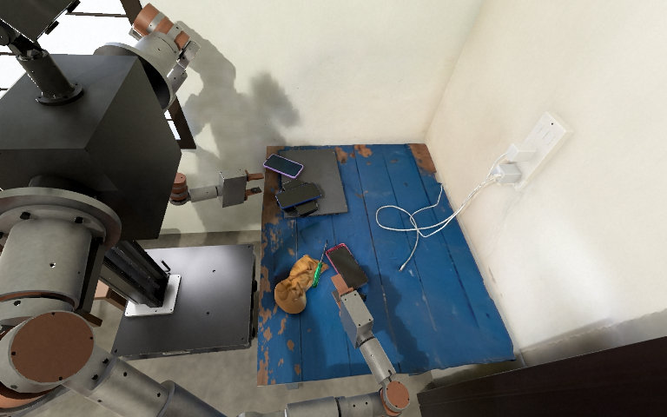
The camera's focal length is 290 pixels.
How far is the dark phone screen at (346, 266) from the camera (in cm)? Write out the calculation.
Actual size ≈ 16.0 cm
Edge pixels: (335, 249), (360, 286)
Apparent size = √((360 - 335)² + (286 - 249)²) = 45 px
Distance from the camera = focal length × actual size / apparent size = 290 × 16.0 / 45 = 103.1 cm
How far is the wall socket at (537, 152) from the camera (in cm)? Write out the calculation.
Actual size ≈ 9.0 cm
Edge pixels: (523, 140), (548, 161)
Apparent size = √((548 - 523)² + (161 - 140)²) = 33 px
Distance from the camera = focal length × actual size / apparent size = 290 × 9.0 / 33 = 79.1 cm
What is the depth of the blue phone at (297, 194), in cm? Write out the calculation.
Actual size ≈ 16.6 cm
Edge pixels: (277, 201), (318, 188)
Apparent size = √((318 - 277)² + (201 - 188)²) = 43 px
Distance from the camera = focal length × actual size / apparent size = 290 × 16.6 / 43 = 112.0 cm
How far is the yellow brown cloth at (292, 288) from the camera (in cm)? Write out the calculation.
Actual size ≈ 19.7 cm
Edge pixels: (285, 311), (304, 255)
Apparent size = √((304 - 285)² + (311 - 255)²) = 59 px
Distance from the camera = focal length × actual size / apparent size = 290 × 19.7 / 59 = 96.8 cm
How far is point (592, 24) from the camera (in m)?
0.643
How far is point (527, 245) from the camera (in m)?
0.851
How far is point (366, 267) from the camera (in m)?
1.019
